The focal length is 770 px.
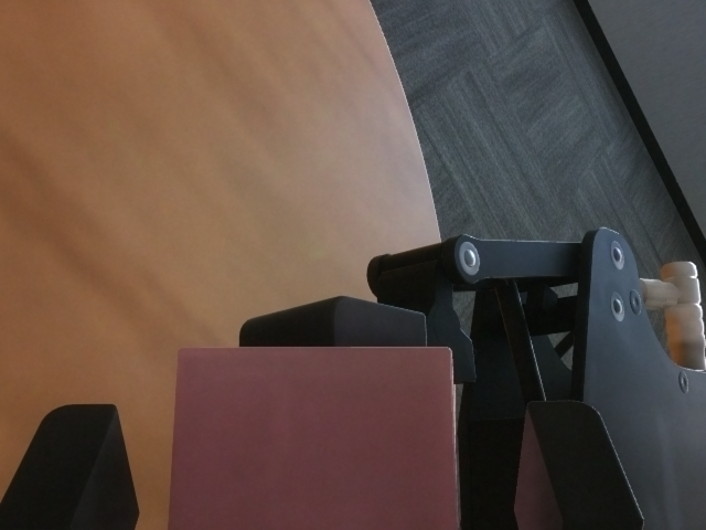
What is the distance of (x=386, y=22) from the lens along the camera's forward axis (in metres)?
1.869

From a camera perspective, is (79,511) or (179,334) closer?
(79,511)

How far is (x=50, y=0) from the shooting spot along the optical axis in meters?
0.240

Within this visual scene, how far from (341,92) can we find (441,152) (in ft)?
5.153

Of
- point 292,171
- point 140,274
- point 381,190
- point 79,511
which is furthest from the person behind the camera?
point 381,190

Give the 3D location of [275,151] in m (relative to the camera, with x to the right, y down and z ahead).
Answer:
(-0.030, -0.043, 0.295)

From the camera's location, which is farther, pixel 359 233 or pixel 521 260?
pixel 359 233

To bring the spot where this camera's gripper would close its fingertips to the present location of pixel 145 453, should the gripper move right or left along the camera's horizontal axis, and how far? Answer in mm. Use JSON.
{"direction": "left", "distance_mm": 56}

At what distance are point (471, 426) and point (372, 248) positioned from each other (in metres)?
0.186

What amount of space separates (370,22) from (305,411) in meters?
0.317

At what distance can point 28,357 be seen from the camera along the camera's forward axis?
0.202 meters

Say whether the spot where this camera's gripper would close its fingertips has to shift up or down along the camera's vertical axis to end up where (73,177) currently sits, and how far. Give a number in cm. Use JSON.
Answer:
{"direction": "up", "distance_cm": 5.2}

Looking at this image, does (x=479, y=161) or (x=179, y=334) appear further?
(x=479, y=161)

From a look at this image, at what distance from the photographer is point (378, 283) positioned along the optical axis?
121 mm

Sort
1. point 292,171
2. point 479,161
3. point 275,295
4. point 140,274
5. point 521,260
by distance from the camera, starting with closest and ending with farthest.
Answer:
point 521,260
point 140,274
point 275,295
point 292,171
point 479,161

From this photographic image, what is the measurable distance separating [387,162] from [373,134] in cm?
1.4

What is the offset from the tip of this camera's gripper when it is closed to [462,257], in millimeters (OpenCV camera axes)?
(20, -27, 24)

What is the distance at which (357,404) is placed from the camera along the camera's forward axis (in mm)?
82

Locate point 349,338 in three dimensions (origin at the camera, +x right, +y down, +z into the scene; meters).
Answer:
(0.000, 0.009, 0.093)

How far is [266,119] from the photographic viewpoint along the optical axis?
0.972 ft

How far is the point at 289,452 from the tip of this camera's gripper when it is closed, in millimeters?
11

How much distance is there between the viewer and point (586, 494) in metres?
0.077

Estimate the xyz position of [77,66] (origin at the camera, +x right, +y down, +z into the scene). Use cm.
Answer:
(-8.6, -6.2, 24.0)

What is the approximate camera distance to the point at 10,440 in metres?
0.193

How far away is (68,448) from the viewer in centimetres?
8.3

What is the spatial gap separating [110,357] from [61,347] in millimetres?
15

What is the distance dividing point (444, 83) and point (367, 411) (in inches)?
77.92
